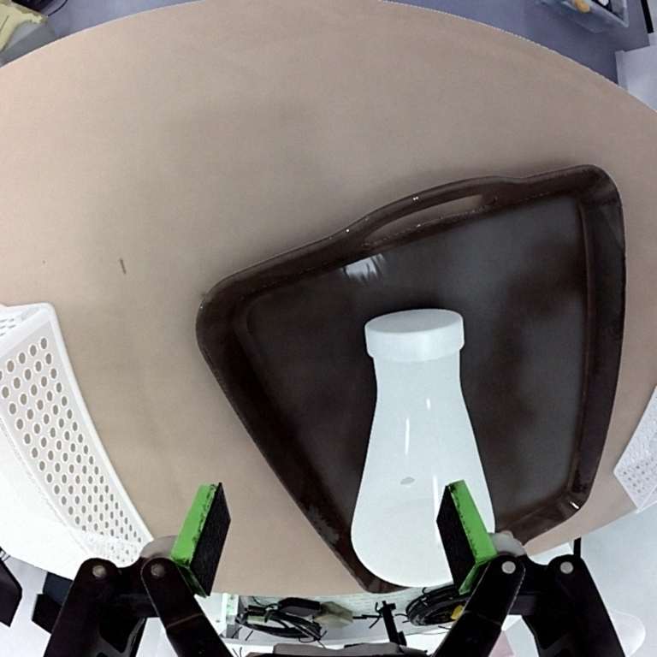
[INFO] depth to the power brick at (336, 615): 24 in.
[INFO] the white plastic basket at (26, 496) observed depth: 6 in.
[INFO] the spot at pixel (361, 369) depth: 8 in.
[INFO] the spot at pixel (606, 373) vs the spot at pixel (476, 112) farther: The spot at pixel (606, 373).
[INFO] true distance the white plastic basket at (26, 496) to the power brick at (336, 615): 30 in.
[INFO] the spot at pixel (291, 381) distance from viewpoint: 9 in.
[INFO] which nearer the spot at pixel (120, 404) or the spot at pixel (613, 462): The spot at pixel (120, 404).
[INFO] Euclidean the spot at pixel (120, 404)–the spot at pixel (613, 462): 22 in.
